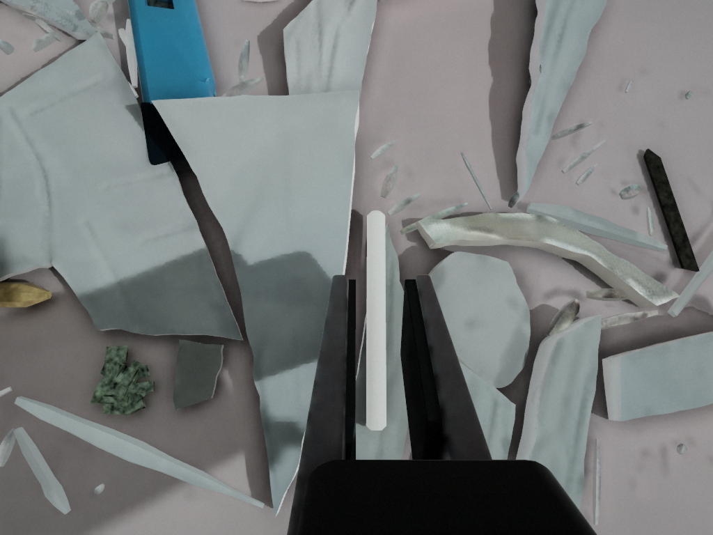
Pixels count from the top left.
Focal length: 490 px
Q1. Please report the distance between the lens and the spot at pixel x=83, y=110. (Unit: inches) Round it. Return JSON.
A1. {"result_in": 8}

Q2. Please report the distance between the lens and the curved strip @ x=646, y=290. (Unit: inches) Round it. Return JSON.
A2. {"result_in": 7}

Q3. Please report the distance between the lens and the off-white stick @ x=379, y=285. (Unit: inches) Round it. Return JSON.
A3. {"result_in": 7}

